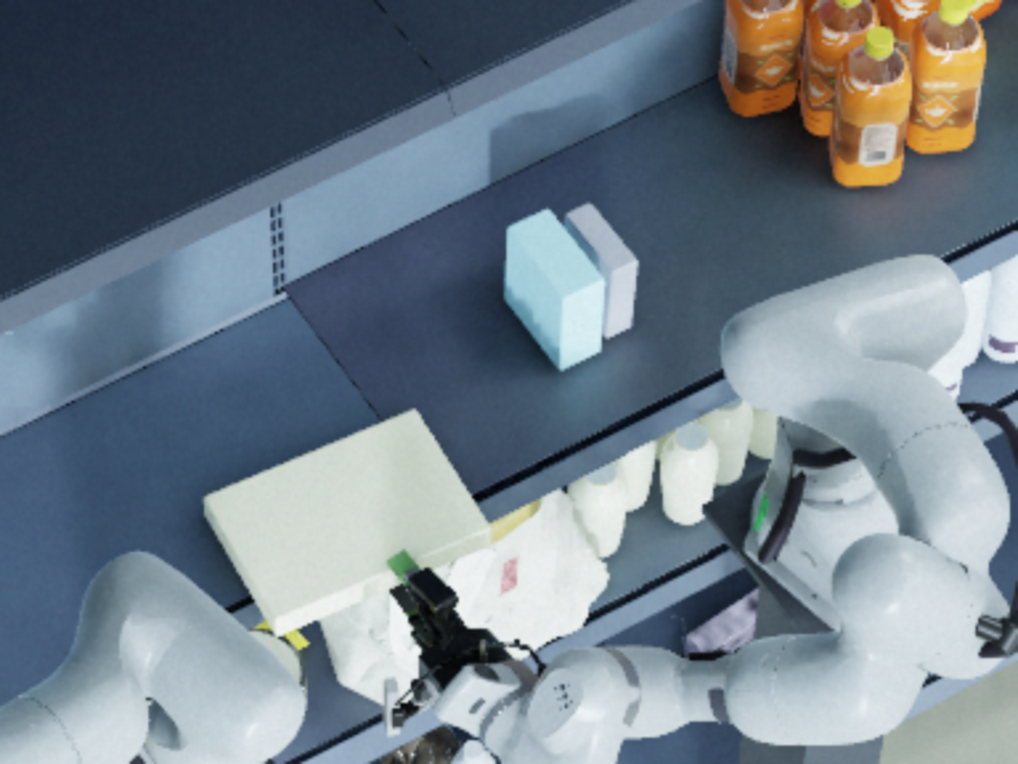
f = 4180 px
Wider than 0.5 ft? I mean the orange tea bottle at pixel (878,123).
A: Yes
B: No
Answer: B
